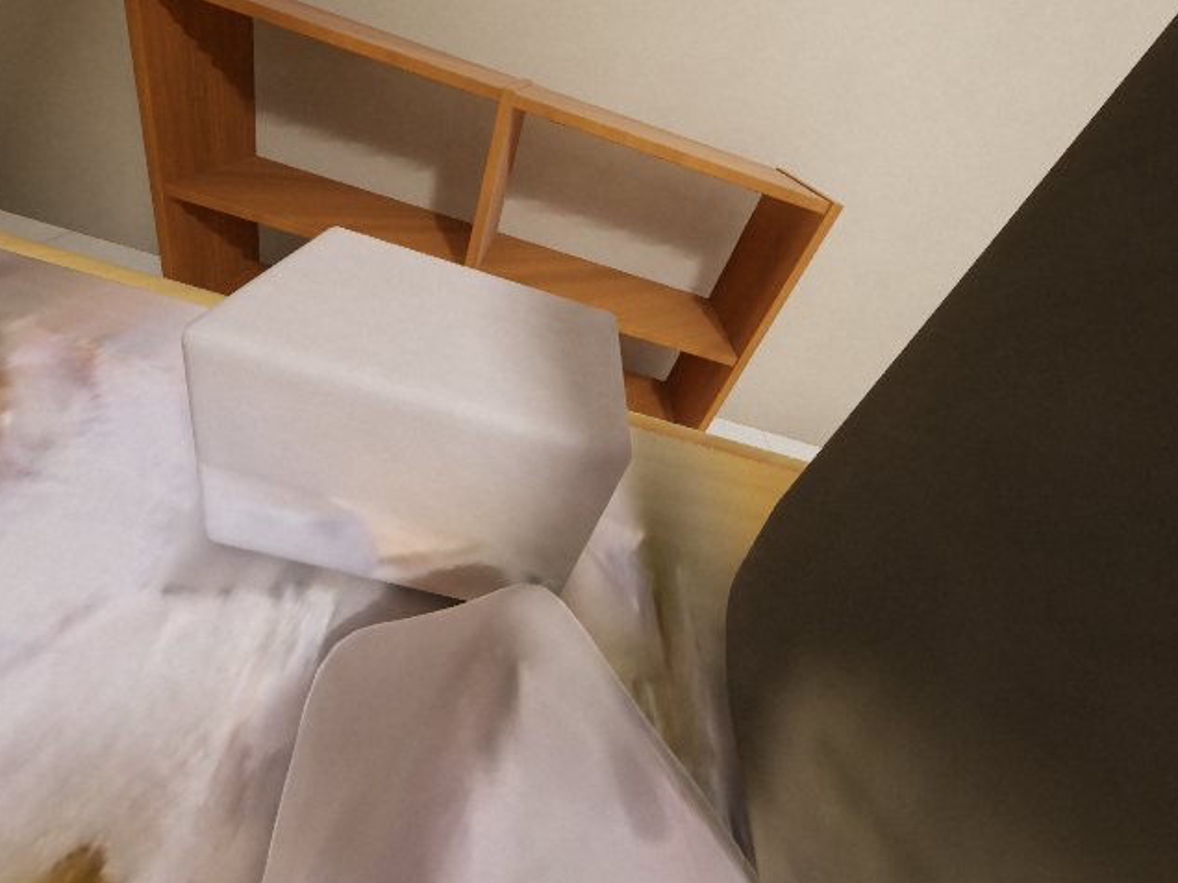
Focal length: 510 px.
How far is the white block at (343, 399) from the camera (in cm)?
14.2
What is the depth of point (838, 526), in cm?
14.4
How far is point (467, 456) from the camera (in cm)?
15.0
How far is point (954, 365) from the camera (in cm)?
12.5
